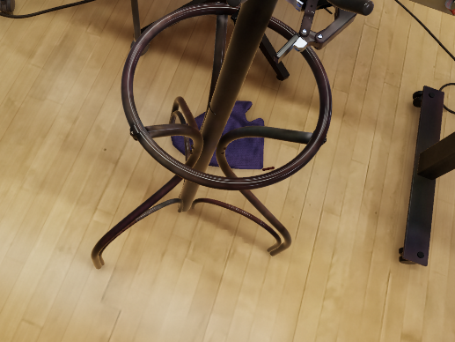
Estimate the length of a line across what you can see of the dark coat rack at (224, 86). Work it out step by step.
Real span ≈ 30.3 cm
Edges: (122, 102), (325, 137)
Span in the image = √((325 - 122)² + (137 - 102)²) = 206 px
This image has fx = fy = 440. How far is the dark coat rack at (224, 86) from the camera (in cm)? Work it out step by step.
Distance from the camera = focal length × real span / span in the image = 440 × 30.3 / 206 = 64.7 cm
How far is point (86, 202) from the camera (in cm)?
127.5
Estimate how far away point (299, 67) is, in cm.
153.3
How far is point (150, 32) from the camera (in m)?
0.695
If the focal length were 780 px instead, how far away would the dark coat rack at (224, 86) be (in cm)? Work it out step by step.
Distance from the camera = focal length × real span / span in the image = 780 × 30.3 / 206 = 114.7 cm
